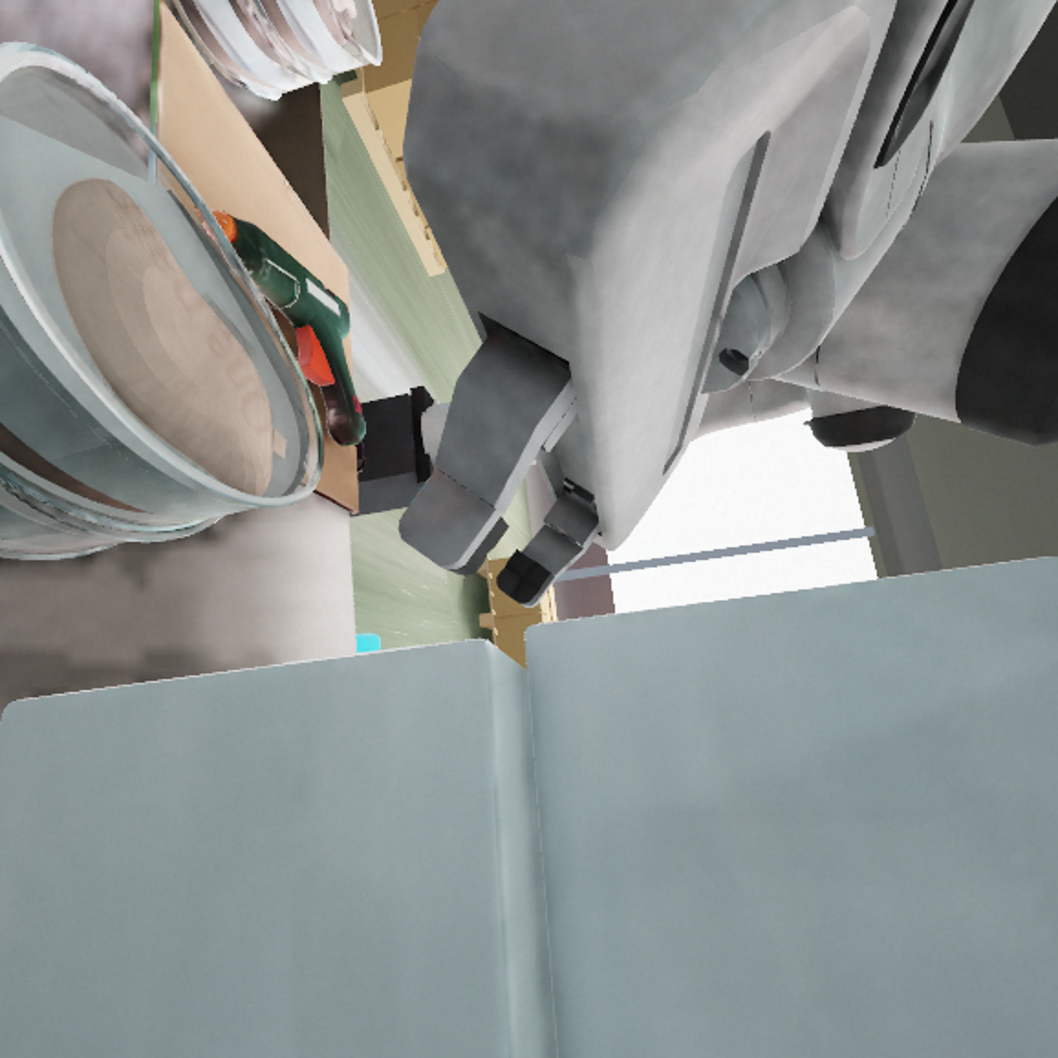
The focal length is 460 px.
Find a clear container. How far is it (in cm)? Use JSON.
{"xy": [116, 328], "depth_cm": 15.7}
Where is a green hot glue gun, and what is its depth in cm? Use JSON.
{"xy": [323, 348], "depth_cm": 46.1}
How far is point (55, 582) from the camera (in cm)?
23.7
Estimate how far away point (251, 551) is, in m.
0.372
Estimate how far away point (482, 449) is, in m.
0.099
